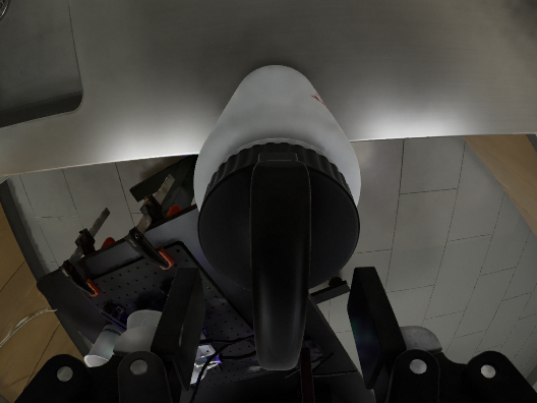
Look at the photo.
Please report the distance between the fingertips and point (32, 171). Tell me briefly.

442 millimeters in a straight line.

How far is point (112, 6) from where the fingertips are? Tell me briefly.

Looks like 342 millimeters.

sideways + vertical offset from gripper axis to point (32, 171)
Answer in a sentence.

Shift 346 millimeters left and 65 millimeters down.

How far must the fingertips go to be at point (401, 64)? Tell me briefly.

302 millimeters from the fingertips.

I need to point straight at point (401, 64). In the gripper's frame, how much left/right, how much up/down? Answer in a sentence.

Move 140 millimeters right and 63 millimeters up.

